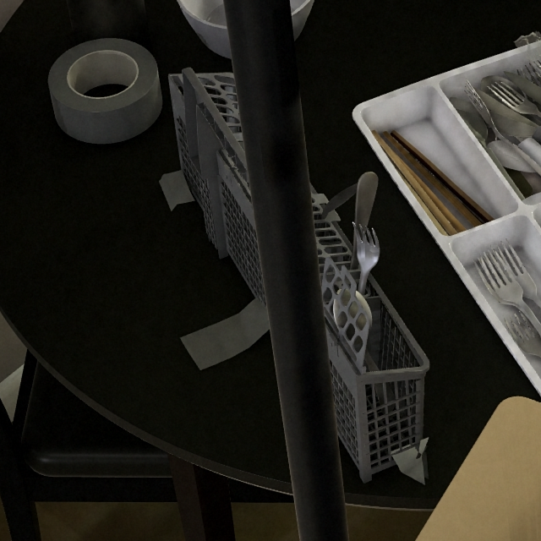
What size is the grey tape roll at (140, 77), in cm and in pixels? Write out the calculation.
Physical size ≈ 12.0 cm
Edge pixels: (51, 101), (159, 80)
Size in the image = sqrt((159 - 51)^2 + (101 - 80)^2) = 110 px
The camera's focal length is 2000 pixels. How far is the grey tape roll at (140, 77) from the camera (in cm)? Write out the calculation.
Distance from the camera = focal length * physical size / size in the image = 2000 * 12.0 / 110 = 218.2 cm
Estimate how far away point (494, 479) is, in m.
1.54
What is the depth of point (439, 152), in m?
2.15
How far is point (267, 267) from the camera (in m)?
1.02
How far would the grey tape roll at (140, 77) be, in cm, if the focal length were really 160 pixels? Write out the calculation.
Distance from the camera = focal length * physical size / size in the image = 160 * 12.0 / 110 = 17.5 cm
